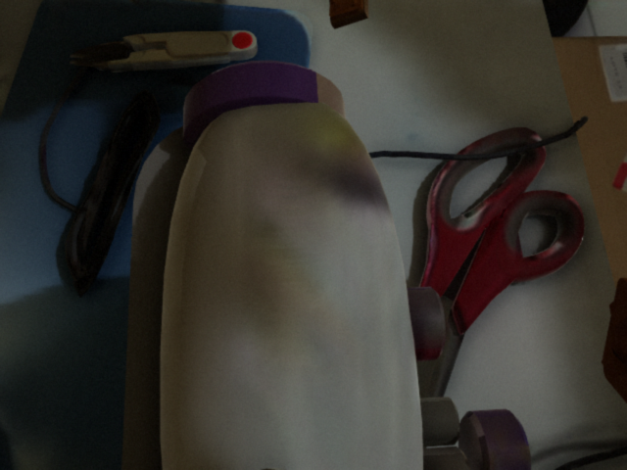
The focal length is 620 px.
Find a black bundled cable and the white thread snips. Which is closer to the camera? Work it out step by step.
Black bundled cable: pixel (80, 234), depth ≈ 33.3 cm
White thread snips: pixel (185, 44), depth ≈ 38.2 cm
Depths: 33.3 < 38.2
Closer: black bundled cable
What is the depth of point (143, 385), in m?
0.155
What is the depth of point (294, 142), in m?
0.150
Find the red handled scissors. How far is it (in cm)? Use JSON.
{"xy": [494, 211], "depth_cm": 34.4}
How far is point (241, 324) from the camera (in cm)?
13.0
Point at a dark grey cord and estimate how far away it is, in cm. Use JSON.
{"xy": [539, 143], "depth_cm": 35.3}
